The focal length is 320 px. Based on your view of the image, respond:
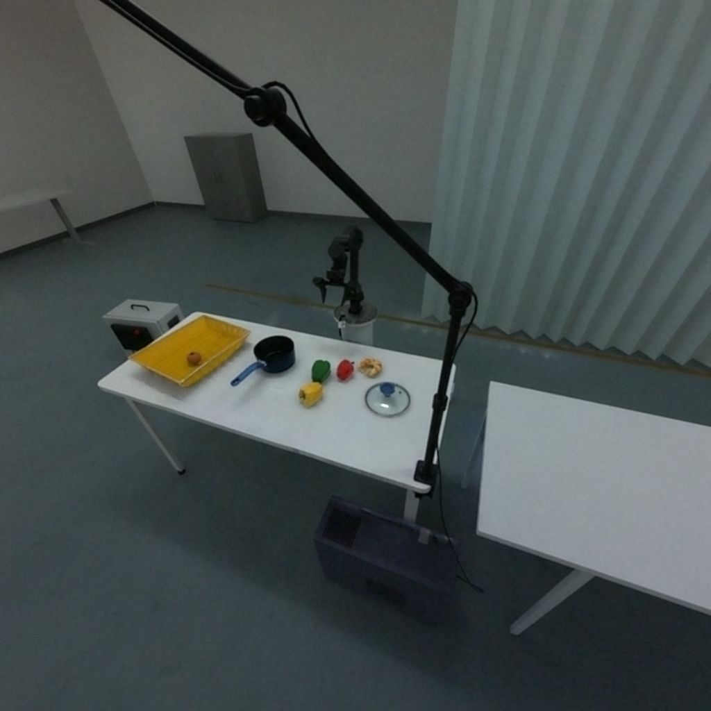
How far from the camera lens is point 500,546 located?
4.935 ft

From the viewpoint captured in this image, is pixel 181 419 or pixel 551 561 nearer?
pixel 551 561

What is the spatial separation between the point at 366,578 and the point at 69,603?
1.306m

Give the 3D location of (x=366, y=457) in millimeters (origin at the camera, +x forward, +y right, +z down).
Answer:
(1040, 37, 329)

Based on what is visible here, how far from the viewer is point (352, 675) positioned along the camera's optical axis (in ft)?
3.915

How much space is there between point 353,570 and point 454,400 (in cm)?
130.0

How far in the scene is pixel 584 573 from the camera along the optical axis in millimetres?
827

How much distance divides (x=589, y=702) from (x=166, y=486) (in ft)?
6.679

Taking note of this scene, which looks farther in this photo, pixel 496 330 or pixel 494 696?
pixel 496 330

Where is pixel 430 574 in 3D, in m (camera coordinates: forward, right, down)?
(1.069, 0.247, 0.724)

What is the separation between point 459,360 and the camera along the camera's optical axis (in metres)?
2.525

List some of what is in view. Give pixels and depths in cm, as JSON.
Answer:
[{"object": "side table", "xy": [643, 519], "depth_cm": 86.6}, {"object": "clear glass lid", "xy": [398, 396], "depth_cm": 121.2}, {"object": "black pot", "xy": [274, 348], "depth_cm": 146.3}, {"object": "dark rectangular box", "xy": [419, 583], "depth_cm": 105.3}, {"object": "yellow basket", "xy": [210, 346], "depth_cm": 150.8}]

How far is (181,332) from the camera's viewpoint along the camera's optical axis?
5.013 ft

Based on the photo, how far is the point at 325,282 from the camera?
1.308 metres

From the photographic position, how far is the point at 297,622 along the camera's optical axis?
51.86 inches

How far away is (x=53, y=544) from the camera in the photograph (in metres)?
1.585

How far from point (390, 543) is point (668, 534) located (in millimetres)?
777

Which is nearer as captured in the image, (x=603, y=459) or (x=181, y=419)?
(x=603, y=459)
